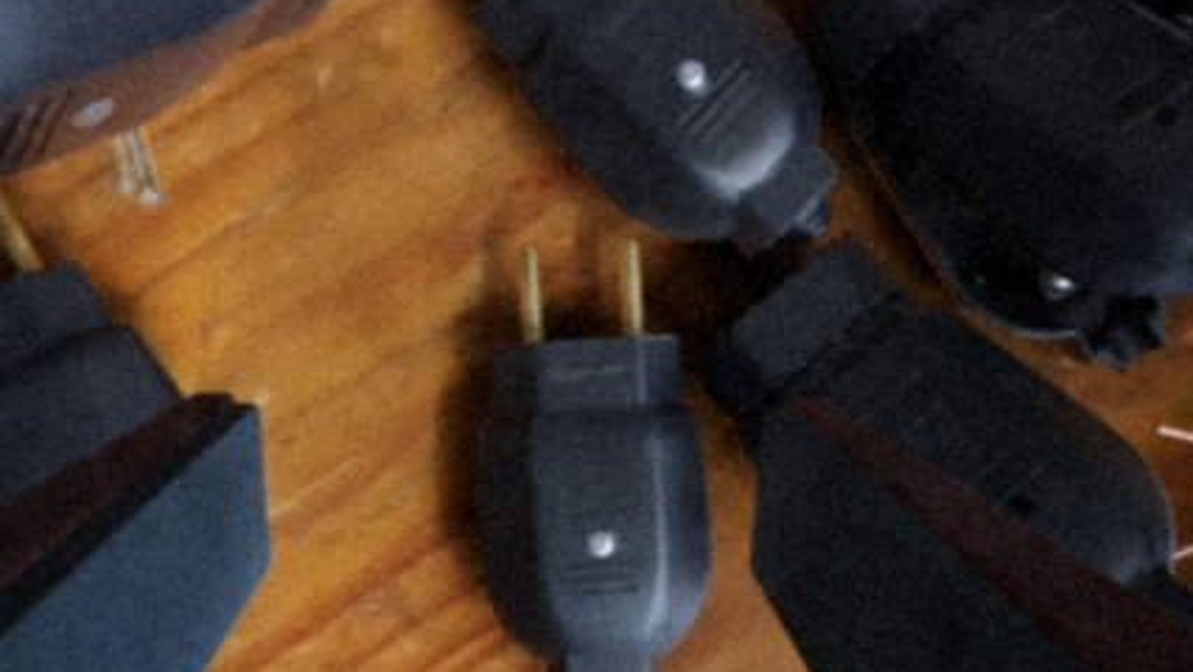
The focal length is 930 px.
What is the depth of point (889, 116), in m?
0.163
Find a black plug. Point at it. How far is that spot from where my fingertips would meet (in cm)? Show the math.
Where the fingertips would meet: pixel (512, 477), depth ≈ 10.8 cm
Black plug: pixel (595, 533), depth ≈ 16.7 cm
Forward = object depth − fingertip depth = 16.7 − 10.8 = 5.9 cm
Right of the fingertips ≈ 1.3 cm
Down from the fingertips ≈ 1.1 cm
Total distance = √(forward² + right² + down²) = √(5.9² + 1.3² + 1.1²) = 6.1 cm
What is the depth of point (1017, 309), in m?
0.183
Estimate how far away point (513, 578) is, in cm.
17.2
